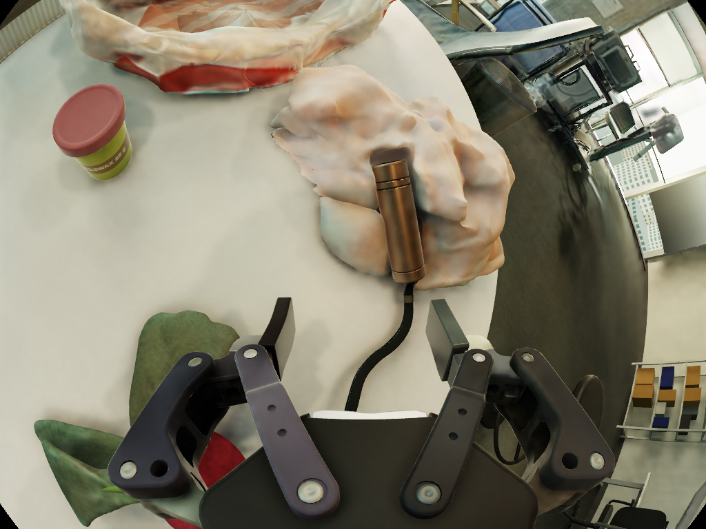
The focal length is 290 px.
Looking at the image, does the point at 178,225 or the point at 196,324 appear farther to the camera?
the point at 178,225

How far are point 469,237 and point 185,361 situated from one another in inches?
7.88

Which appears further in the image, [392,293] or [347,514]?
[392,293]

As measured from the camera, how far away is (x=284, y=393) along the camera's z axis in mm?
76

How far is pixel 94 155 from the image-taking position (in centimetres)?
11.6

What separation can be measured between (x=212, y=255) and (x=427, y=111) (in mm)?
189

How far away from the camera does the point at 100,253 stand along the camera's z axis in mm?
144

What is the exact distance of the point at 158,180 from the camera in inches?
6.64

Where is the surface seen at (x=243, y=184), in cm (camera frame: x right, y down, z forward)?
(-7.8, -5.7, 19.6)

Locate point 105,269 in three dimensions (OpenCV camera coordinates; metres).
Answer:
(-0.162, 0.003, 0.145)

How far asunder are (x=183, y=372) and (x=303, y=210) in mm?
152

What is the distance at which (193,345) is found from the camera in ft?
0.453

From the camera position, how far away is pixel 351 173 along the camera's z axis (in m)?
0.196

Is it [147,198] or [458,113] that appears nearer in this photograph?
[147,198]

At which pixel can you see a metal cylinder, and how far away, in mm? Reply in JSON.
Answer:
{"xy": [394, 198], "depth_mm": 192}

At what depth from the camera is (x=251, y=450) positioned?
0.543 feet

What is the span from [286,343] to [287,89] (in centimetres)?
21.6

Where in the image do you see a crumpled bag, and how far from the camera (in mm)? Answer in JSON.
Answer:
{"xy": [466, 224], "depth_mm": 205}

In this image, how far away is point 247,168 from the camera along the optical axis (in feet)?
0.653
